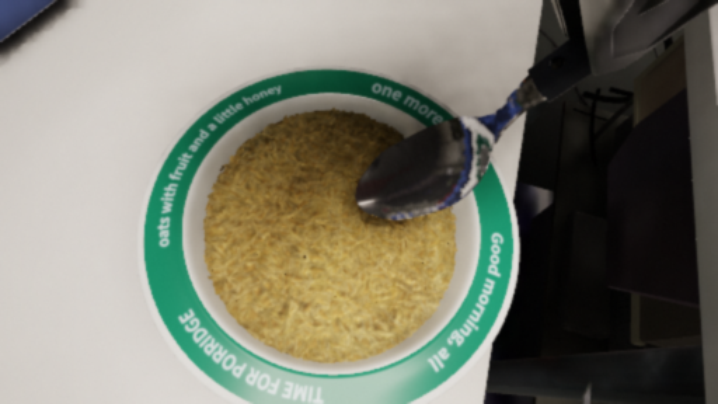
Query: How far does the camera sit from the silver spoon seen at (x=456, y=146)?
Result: about 16.6 centimetres
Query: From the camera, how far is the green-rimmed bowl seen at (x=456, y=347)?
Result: about 17.1 centimetres
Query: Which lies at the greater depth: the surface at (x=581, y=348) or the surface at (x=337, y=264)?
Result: the surface at (x=581, y=348)
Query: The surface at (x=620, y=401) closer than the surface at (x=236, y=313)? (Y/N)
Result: N
